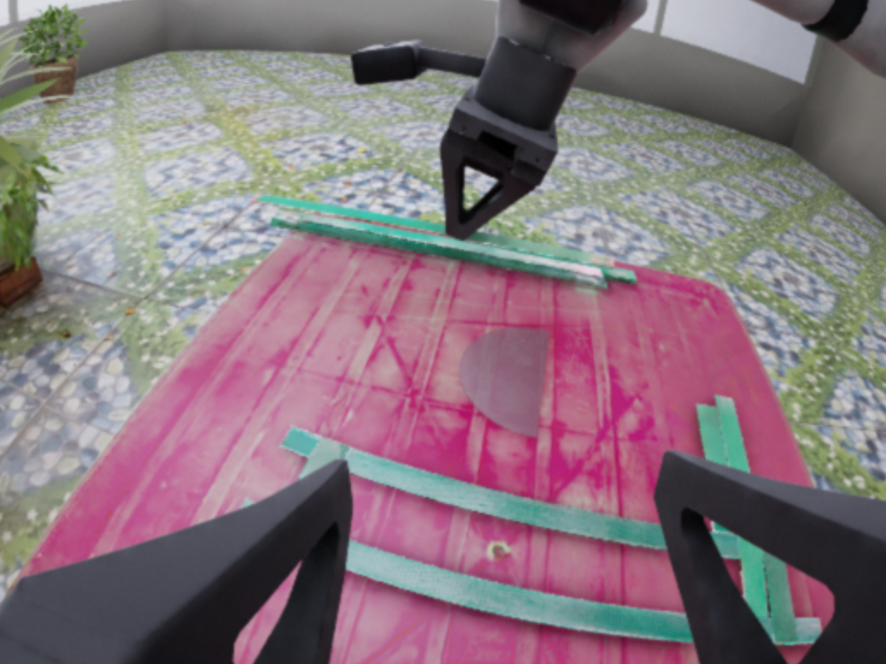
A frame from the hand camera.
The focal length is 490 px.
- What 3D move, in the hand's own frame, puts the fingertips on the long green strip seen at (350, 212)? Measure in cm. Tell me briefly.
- Estimate: 9cm to the left, 3cm up and 29cm forward.
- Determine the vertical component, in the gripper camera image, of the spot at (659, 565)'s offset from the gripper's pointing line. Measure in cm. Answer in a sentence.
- Nudge it 12cm down.
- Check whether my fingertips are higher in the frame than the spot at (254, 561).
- Yes.
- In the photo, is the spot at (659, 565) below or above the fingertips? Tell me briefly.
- The spot at (659, 565) appears below the fingertips in the photo.
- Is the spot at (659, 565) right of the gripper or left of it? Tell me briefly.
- Looks like right.
